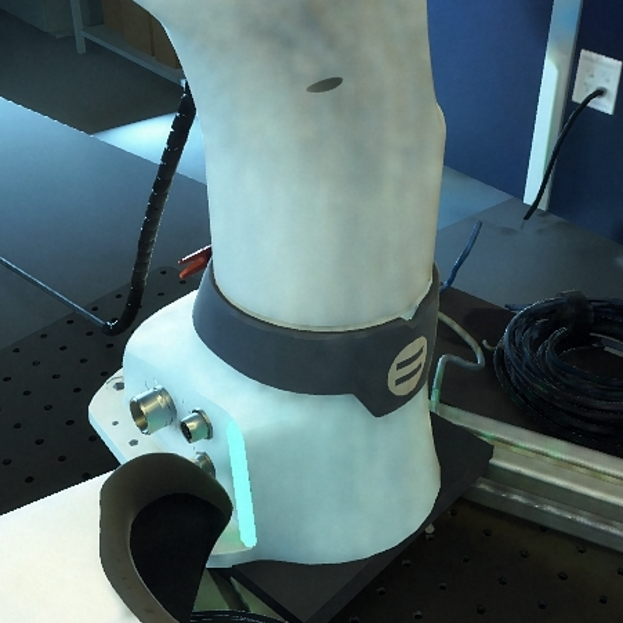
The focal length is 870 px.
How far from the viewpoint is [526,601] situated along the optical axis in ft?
1.634

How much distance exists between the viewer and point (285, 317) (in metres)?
0.394

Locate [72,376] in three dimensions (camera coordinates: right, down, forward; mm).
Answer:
(-181, 49, 665)

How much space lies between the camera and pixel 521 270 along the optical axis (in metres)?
2.454

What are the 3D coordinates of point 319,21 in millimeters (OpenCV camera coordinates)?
(3, -92, 272)

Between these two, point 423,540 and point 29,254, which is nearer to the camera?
point 423,540

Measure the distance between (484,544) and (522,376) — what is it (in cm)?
15.8

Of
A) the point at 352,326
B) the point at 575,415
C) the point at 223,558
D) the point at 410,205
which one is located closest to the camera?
the point at 410,205

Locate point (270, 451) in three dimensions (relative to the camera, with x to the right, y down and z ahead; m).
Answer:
(-0.020, 0.068, 0.427)

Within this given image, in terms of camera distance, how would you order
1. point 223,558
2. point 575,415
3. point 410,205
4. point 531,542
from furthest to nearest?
point 575,415
point 531,542
point 223,558
point 410,205

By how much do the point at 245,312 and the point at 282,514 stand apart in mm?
112

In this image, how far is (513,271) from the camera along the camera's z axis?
2448 millimetres

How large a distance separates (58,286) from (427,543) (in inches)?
16.96

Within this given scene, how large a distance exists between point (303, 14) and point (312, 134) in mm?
70

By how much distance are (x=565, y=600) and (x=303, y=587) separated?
0.525 ft

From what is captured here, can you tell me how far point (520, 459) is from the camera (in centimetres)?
53.7

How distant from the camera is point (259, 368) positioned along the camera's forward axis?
410 mm

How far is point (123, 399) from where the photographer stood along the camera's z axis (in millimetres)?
551

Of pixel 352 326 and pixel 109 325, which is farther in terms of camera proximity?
pixel 109 325

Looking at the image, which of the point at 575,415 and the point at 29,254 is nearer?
the point at 575,415

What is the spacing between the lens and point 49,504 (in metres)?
0.371

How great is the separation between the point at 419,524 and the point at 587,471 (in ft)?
0.426

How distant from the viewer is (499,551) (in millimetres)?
527
